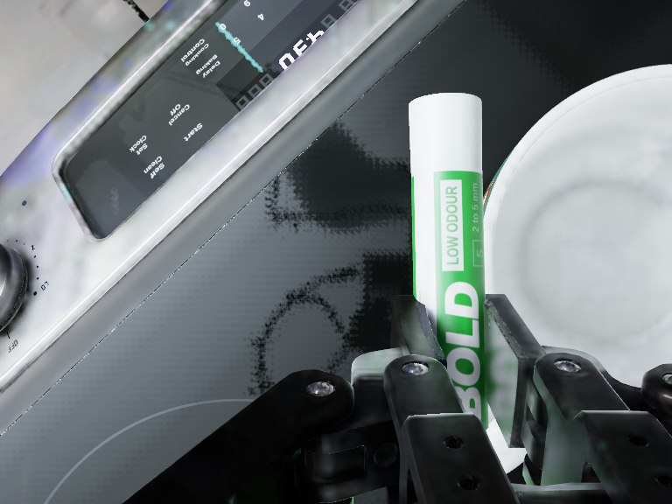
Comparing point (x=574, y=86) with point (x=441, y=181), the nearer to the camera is point (x=441, y=181).
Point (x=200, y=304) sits 31 cm from the camera.
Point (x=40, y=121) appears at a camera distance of 131 cm.
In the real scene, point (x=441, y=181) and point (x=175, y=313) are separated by 19 cm, point to point.
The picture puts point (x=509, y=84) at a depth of 30 cm.
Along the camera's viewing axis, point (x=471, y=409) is 16 cm out.
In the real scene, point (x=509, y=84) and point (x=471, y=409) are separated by 19 cm, point to point.
